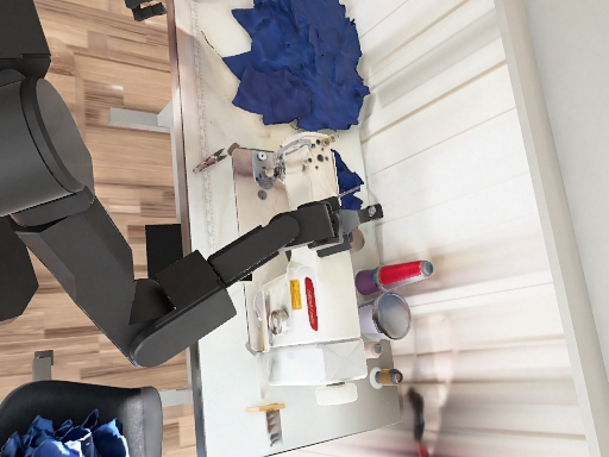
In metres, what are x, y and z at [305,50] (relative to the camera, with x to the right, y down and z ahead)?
(0.002, -0.461, 1.409)

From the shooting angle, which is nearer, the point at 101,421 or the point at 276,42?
the point at 101,421

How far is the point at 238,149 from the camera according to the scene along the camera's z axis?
4.259ft

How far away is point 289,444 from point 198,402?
23.2cm

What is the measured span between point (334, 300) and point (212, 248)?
305 millimetres

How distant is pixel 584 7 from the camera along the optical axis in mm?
1072

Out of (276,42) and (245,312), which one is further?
(276,42)

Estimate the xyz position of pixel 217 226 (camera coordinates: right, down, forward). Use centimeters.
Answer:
(-19.5, -0.4, 121.4)

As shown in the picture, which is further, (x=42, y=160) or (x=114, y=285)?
(x=114, y=285)

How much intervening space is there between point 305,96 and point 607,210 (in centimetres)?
73.9

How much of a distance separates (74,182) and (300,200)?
636 mm

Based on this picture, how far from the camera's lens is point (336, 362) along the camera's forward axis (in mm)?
1060

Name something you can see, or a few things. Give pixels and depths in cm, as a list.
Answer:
- brown thread spool (384, 374): 133.7 cm
- red purple thread cone (360, 282): 138.8 cm
- sewing machine lever (264, 336): 116.1 cm
- plastic tub (378, 323): 129.8 cm
- white sewing machine handwheel (343, 389): 105.0 cm

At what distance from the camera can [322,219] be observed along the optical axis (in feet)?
2.94

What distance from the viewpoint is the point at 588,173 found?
1058mm

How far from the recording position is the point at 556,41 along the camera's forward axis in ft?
3.67

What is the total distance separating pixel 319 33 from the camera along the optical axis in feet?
4.72

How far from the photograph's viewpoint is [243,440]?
1.13m
